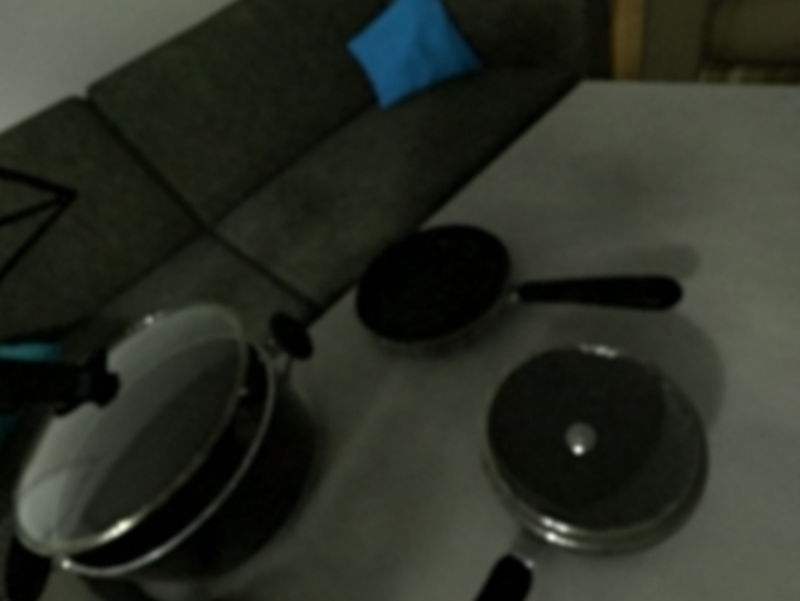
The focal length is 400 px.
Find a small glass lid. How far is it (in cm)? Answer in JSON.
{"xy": [565, 476], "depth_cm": 27.8}
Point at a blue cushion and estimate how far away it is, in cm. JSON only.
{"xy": [417, 45], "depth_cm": 102.1}
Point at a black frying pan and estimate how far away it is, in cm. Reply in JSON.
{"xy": [450, 306], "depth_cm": 50.4}
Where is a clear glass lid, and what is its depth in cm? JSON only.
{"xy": [169, 375], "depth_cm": 33.4}
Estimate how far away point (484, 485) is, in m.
0.36
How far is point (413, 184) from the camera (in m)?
0.81
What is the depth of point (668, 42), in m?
0.91
